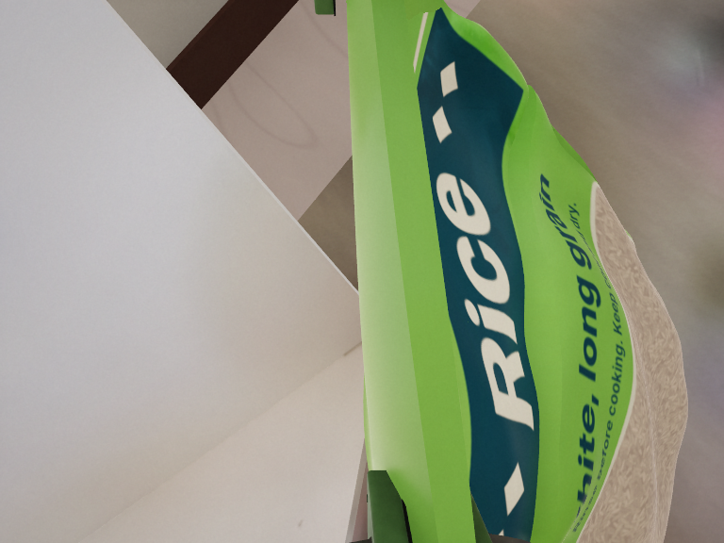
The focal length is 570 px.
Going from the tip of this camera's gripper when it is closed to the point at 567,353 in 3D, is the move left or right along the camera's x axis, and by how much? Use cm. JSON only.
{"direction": "right", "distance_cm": 8.1}

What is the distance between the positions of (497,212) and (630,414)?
0.119 m

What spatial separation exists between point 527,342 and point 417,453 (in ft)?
0.563

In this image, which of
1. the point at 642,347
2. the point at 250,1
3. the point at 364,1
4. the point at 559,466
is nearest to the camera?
the point at 364,1

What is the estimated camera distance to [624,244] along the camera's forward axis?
0.325 metres

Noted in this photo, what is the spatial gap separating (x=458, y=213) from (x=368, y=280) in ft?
0.410

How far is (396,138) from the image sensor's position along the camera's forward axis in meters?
0.121

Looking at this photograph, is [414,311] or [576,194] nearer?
[414,311]

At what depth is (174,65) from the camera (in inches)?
32.16

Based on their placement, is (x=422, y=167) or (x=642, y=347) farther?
(x=642, y=347)

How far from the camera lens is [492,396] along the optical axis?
0.226 metres

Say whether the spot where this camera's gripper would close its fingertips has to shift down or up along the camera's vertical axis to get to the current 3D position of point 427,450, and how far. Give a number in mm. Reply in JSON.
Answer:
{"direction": "up", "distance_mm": 27}

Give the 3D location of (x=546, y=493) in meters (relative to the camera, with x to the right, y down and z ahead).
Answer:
(0.079, 0.095, 0.243)

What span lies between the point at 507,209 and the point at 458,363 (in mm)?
103

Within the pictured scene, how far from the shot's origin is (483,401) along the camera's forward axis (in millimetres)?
222

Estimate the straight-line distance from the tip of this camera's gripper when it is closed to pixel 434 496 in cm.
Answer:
4.2

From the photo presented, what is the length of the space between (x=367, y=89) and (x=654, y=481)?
0.269 m

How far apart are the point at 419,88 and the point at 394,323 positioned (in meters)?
0.172

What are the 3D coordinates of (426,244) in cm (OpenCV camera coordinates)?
(1.3, -0.5, 11.6)

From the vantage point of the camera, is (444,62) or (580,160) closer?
(444,62)

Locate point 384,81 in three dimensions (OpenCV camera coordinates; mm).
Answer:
(5, -42, 124)

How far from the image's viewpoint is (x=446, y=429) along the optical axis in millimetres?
107

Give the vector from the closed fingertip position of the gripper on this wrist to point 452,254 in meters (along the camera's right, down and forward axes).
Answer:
(0.026, -0.067, 0.107)

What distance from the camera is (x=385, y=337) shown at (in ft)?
0.420

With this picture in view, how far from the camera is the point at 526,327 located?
26.9 centimetres

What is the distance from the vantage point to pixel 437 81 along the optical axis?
275 millimetres

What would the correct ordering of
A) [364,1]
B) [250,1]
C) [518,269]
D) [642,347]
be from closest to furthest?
1. [364,1]
2. [518,269]
3. [642,347]
4. [250,1]
